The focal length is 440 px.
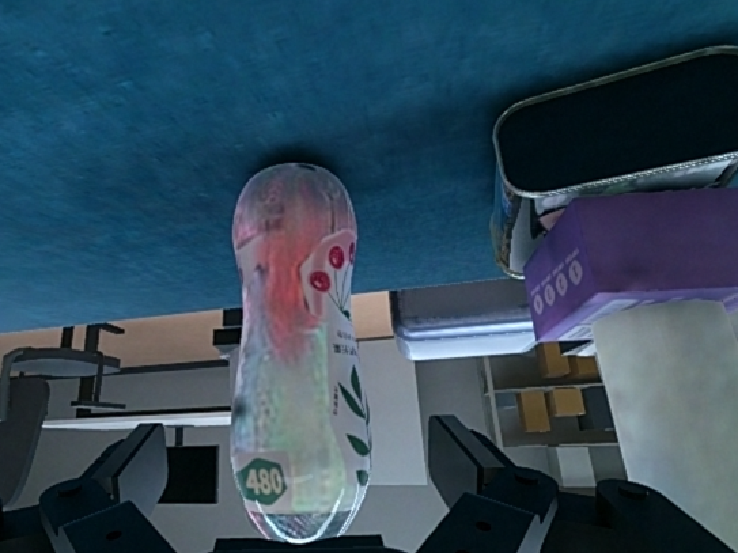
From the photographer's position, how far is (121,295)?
1.274 ft

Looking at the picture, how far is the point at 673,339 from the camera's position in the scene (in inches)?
7.69

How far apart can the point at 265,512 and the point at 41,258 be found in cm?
27.4

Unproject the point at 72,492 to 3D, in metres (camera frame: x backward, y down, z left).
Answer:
(-0.080, 0.047, 0.064)

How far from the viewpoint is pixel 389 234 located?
0.329 meters

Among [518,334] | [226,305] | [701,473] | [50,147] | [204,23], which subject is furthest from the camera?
[518,334]

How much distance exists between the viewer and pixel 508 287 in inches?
22.74

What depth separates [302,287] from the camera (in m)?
0.204

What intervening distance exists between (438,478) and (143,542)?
0.093 m

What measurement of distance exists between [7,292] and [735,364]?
0.503 meters

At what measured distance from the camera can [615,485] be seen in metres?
0.100

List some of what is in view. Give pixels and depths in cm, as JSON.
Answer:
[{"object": "drink bottle", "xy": [320, 394], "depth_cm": 18.3}, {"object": "purple box", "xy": [591, 245], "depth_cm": 19.5}, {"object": "black luncheon meat can", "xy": [583, 132], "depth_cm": 20.8}]

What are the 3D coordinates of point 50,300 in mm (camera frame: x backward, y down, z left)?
(-383, 24, 321)

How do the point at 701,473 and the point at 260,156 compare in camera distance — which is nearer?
the point at 701,473

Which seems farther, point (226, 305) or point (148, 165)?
point (226, 305)

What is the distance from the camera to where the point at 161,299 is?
1.341 ft

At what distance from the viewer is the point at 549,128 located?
212 mm

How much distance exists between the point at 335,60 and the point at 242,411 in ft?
0.495
